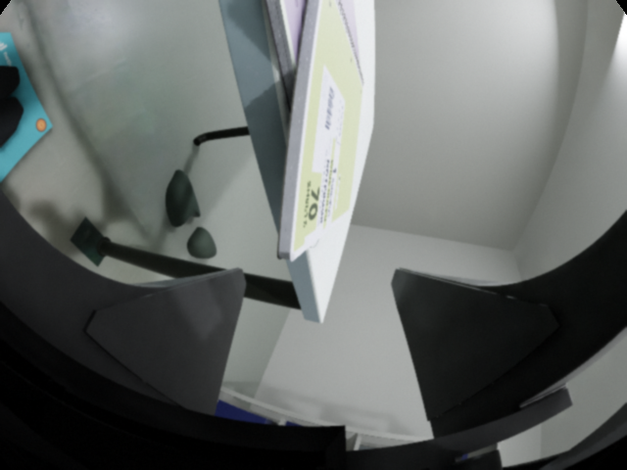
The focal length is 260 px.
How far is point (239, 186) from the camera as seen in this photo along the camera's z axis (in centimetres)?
146.0

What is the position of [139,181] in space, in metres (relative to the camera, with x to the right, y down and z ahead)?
(-0.613, -0.188, 0.778)

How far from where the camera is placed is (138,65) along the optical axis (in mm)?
621

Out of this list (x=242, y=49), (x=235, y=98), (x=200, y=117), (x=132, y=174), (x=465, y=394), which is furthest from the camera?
(x=235, y=98)

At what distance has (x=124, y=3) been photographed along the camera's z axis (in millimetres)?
450

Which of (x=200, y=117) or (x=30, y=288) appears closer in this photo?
(x=30, y=288)

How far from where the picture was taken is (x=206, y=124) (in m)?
1.064

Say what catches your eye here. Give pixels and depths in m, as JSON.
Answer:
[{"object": "green notebook", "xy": [318, 56], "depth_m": 0.139}]

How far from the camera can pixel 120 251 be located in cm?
59.7

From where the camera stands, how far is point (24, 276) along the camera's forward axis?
0.063ft

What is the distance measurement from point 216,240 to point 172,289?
134.8cm

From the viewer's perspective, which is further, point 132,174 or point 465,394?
point 132,174

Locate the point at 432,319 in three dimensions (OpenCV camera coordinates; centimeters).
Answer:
(4.0, 2.9, 8.0)

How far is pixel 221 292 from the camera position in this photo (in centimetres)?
9.3

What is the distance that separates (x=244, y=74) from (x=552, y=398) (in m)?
0.203

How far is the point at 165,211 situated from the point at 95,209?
0.327 meters

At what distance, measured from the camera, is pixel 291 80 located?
14.1cm

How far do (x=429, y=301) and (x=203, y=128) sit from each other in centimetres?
121.5
